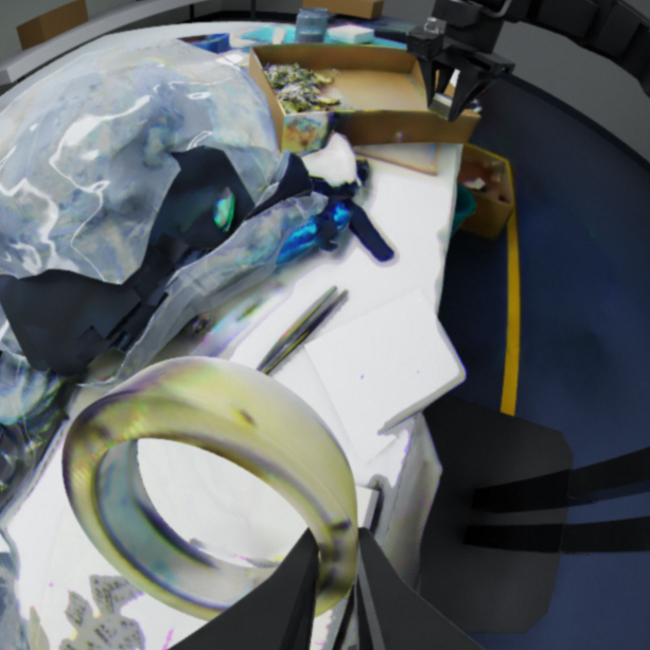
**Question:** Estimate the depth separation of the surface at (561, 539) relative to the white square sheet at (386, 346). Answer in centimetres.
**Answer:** 7.6

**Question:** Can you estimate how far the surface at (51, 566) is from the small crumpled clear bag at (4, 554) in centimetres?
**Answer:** 6.3

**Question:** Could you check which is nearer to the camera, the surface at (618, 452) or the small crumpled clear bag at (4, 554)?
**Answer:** small crumpled clear bag at (4, 554)

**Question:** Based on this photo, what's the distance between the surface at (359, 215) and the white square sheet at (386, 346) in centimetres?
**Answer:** 15.9

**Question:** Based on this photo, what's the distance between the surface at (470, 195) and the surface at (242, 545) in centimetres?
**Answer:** 149.5

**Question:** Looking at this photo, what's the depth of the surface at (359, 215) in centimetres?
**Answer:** 37.2

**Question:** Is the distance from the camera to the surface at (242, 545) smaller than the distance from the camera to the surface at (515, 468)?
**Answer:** yes

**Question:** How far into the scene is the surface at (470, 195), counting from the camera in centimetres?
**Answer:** 132.6

